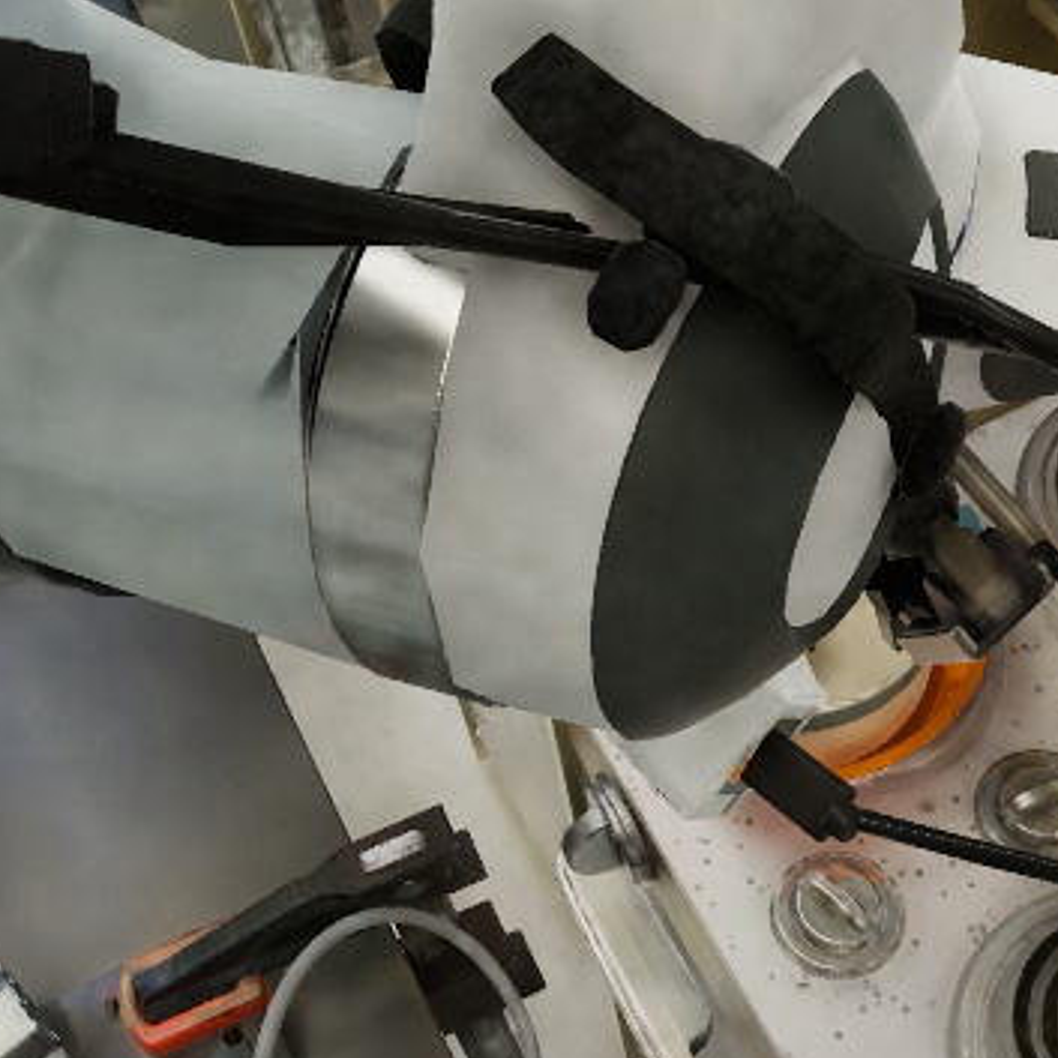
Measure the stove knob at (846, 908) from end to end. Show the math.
Actual size ~ 3.6 cm
Opposite edges: (791, 908), (884, 908)
Size in pixels = 884 - 791 = 93 px
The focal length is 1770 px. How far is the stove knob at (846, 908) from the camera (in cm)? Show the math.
Depth = focal length * actual size / size in pixels = 1770 * 3.6 / 93 = 68.5 cm
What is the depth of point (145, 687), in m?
0.578
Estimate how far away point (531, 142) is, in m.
0.246
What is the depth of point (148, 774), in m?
0.561
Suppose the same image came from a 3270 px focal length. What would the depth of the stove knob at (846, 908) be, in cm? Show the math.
Depth = focal length * actual size / size in pixels = 3270 * 3.6 / 93 = 126.6 cm
